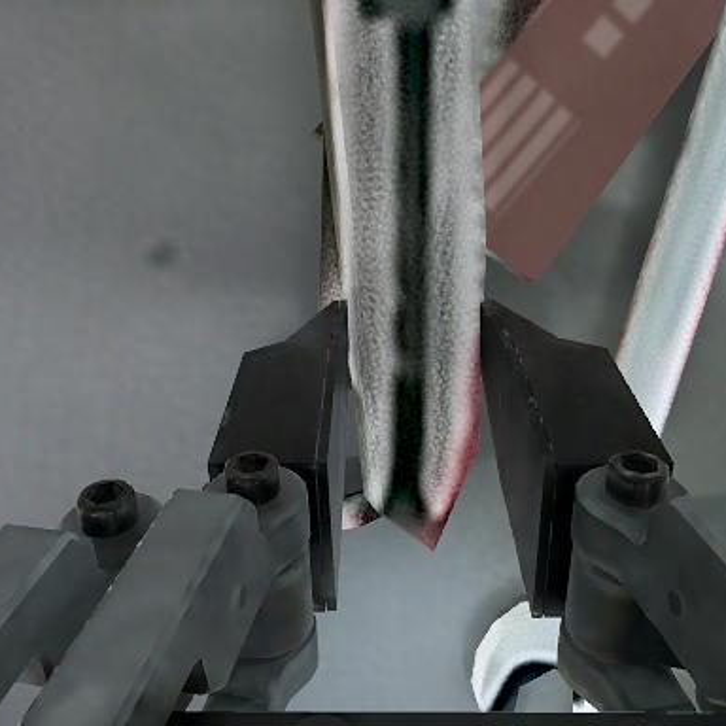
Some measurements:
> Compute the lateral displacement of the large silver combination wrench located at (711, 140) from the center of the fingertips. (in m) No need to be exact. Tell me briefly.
That's 0.05 m to the right.
